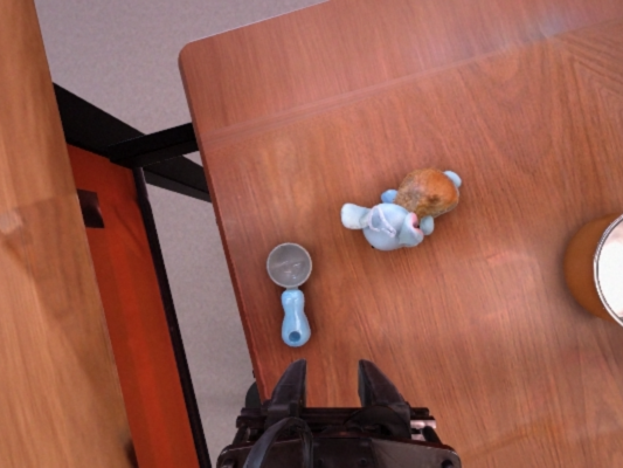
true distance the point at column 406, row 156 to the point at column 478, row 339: 16.7 centimetres
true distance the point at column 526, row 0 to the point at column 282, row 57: 21.7 centimetres
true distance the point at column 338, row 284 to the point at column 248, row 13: 113.1 centimetres
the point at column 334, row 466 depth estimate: 8.5 centimetres
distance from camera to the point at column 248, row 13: 87.9 centimetres
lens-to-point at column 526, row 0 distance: 19.2 centimetres
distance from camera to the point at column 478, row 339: 18.9 centimetres
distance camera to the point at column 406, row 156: 19.8 centimetres
